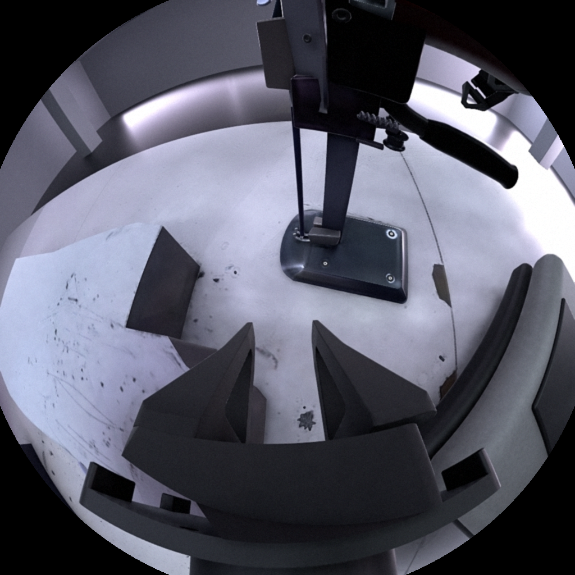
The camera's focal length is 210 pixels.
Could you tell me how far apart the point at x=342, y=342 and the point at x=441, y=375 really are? 0.362 m
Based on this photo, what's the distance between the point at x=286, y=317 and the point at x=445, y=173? 0.670 m
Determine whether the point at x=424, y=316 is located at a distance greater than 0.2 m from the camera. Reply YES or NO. YES
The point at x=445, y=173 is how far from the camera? 0.486 m
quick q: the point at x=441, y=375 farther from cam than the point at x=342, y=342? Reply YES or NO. YES
